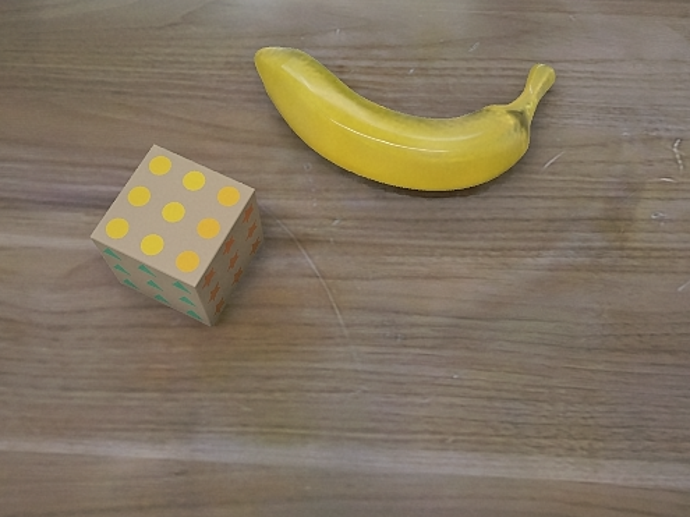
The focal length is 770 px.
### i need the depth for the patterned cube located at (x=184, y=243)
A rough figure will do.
35 cm

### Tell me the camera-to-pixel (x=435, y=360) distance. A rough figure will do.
39 cm

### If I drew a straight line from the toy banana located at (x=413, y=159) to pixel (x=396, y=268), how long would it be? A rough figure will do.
6 cm

